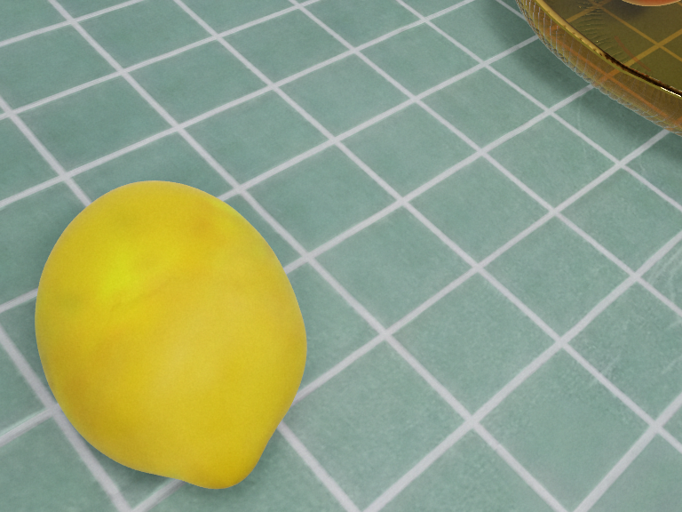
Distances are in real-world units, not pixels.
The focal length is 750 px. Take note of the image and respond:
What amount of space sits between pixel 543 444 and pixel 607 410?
27mm

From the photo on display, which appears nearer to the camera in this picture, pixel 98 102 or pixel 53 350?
pixel 53 350

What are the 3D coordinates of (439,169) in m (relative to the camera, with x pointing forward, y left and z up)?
(0.295, -0.039, 0.034)

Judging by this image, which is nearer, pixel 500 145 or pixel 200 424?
pixel 200 424

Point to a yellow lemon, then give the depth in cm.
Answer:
[181, 276], 16.7 cm

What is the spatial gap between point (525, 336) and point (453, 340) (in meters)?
0.026

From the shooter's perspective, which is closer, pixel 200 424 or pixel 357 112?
pixel 200 424

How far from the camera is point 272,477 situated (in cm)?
20.7

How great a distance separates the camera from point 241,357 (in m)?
0.167

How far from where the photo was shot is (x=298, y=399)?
22.3 cm

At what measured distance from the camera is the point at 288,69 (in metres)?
0.320

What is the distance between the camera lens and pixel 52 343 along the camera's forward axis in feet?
0.569

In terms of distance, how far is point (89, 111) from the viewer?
0.935 ft

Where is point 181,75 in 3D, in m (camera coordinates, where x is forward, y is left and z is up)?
(0.307, 0.065, 0.074)

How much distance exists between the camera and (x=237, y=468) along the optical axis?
0.170 m

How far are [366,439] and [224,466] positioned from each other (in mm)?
61

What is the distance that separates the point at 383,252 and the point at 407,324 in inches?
1.21

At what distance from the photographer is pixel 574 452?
22.7cm
